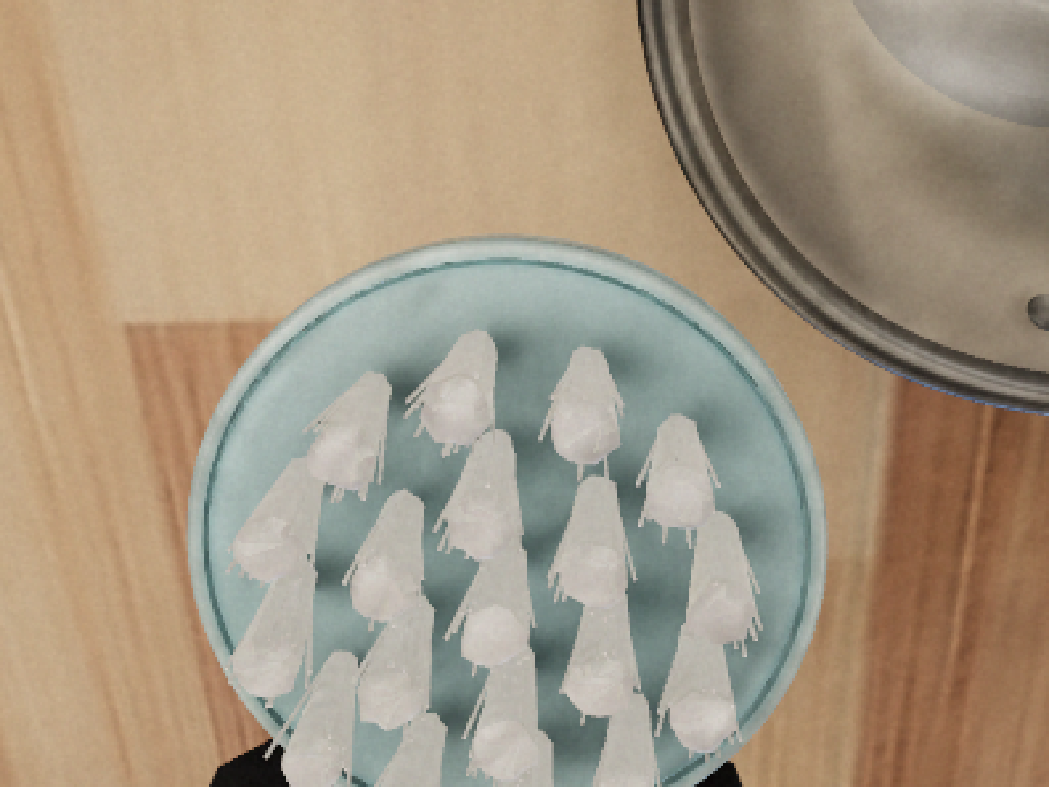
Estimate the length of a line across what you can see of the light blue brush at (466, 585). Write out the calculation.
True size ≈ 3.8 cm
Edge pixels: (291, 784), (712, 306)
Apparent size = √((712 − 291)² + (784 − 306)²) = 637 px
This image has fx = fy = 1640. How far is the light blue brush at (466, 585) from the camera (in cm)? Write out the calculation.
Depth = focal length × true size / apparent size = 1640 × 3.8 / 637 = 9.8 cm
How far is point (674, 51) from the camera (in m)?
0.14
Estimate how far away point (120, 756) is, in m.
0.24
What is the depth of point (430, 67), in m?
0.17
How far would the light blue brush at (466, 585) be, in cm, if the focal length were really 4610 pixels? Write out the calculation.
Depth = focal length × true size / apparent size = 4610 × 3.8 / 637 = 27.5 cm
